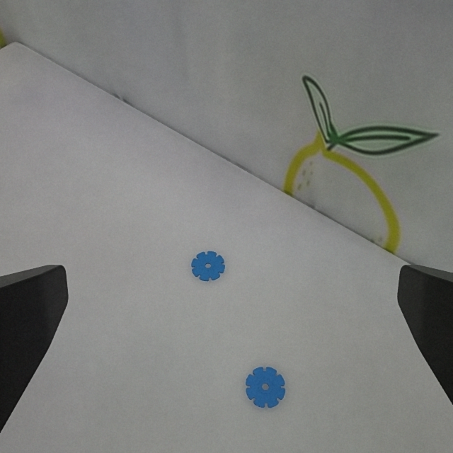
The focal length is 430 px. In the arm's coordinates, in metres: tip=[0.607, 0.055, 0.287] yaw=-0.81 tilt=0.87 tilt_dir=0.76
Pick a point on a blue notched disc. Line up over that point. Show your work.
Blue notched disc: pixel (214, 265)
Going straight down, the gripper lands at: (230, 444)
Error right in the image ≈ -0.014 m
Error up in the image ≈ 0.158 m
Image right, in the arm's axes = (cos(yaw), sin(yaw)) = (cos(-0.81), sin(-0.81)) = (0.689, -0.724)
Image up, in the arm's axes = (-sin(yaw), cos(yaw)) = (0.724, 0.689)
Move = error right · image right + error up · image up = -0.014 · (0.689, -0.724) + 0.158 · (0.724, 0.689) = (0.105, 0.119) m
Target = tip + move = (0.607, 0.055) + (0.105, 0.119) = (0.712, 0.174) m
Length of the move = √(0.105² + 0.119²) = 0.159 m
Lined up to begin with (within 0.02 m)? 0.159 ≥ 0.02, so no
